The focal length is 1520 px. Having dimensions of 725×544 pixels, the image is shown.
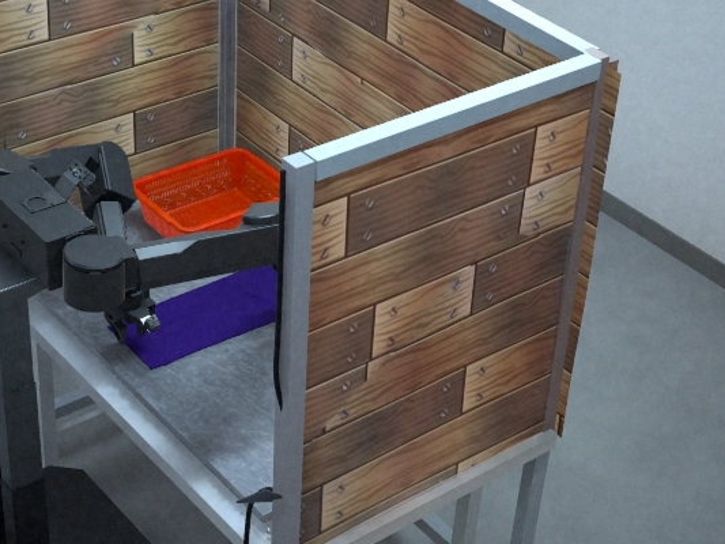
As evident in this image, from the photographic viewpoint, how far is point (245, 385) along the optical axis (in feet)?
11.083

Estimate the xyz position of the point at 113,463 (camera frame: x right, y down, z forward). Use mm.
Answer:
(-695, 534, 4253)

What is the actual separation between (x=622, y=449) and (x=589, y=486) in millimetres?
201

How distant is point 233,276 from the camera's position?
3.705 meters

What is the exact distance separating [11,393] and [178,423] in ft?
1.176

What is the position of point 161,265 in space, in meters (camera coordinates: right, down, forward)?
(-0.391, -0.012, 2.961)

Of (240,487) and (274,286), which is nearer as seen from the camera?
(240,487)

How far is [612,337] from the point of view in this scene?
192.28 inches

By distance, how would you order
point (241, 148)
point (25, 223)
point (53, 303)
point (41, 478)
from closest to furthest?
point (25, 223), point (41, 478), point (53, 303), point (241, 148)

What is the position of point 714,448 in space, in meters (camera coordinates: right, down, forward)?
(1.036, 0.518, 4.473)

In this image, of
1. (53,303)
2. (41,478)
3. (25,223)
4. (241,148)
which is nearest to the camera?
(25,223)

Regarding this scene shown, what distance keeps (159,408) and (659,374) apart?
198.9 cm

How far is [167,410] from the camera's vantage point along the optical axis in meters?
3.293

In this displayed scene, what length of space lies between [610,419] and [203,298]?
4.923 ft

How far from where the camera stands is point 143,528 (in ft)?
13.300

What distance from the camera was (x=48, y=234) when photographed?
294.6 cm

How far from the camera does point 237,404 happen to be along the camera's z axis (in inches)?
130.83

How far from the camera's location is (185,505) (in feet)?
13.568

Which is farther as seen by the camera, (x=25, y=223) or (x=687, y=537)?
(x=687, y=537)

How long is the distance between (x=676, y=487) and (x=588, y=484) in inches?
10.01

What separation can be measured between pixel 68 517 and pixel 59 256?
38.99 inches

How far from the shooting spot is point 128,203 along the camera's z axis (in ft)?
11.278
